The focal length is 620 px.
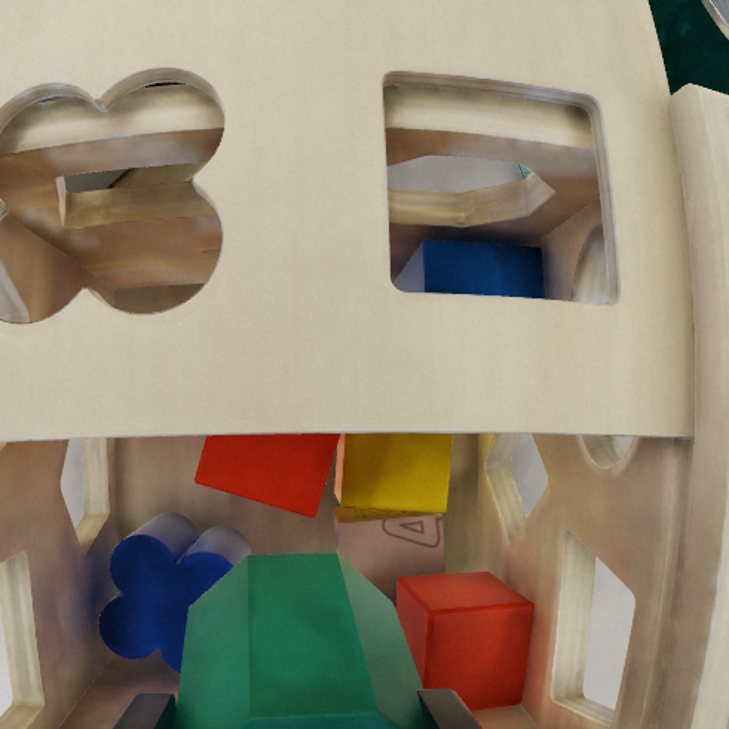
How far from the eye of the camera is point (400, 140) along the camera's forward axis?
0.321ft

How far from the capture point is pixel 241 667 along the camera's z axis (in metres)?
0.073

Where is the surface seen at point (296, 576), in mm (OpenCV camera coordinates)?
(-11, 34, 94)

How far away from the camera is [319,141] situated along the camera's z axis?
0.280 feet

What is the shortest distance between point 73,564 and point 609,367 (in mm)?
137

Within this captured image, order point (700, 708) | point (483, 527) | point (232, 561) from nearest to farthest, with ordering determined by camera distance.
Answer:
point (700, 708) → point (232, 561) → point (483, 527)

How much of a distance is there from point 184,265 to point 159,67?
93 mm

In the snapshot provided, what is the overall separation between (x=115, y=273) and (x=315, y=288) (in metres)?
0.115

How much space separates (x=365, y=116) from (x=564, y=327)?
0.041 meters

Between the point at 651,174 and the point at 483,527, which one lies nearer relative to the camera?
the point at 651,174

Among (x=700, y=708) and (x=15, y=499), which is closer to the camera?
(x=700, y=708)

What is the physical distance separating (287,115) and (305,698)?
79 mm

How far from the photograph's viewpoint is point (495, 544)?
7.10 inches

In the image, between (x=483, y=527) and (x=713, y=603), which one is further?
(x=483, y=527)

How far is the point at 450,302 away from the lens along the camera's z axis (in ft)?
0.279

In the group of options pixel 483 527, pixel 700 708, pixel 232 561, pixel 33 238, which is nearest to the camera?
pixel 700 708

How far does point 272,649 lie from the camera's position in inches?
2.98

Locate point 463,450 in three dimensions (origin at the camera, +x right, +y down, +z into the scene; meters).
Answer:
(0.033, 0.028, 0.203)

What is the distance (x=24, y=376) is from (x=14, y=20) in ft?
0.203

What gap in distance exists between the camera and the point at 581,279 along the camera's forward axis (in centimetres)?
13.3

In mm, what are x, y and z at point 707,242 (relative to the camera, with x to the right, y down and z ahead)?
(52, -21, 84)

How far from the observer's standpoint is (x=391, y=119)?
0.093 meters

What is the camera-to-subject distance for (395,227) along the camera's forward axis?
14.6 centimetres
